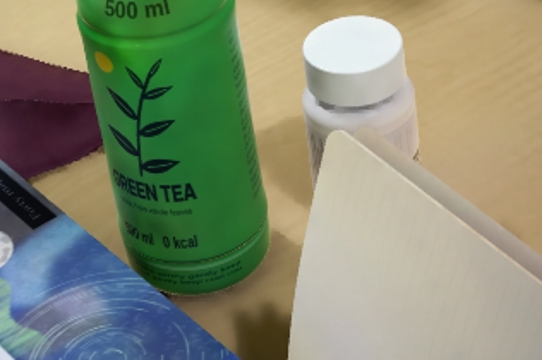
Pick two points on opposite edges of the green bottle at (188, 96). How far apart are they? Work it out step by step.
Actual size ~ 6.6 cm
Edges: (96, 111), (248, 88)
Apparent size = sqrt((248 - 96)**2 + (111 - 88)**2) = 154 px
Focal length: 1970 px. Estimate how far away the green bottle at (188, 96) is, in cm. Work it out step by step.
Depth = focal length * actual size / apparent size = 1970 * 6.6 / 154 = 84.4 cm
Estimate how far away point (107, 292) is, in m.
0.85
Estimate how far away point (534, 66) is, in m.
0.99
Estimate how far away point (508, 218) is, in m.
0.90
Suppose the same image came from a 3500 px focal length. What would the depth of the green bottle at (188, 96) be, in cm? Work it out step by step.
Depth = focal length * actual size / apparent size = 3500 * 6.6 / 154 = 150.0 cm
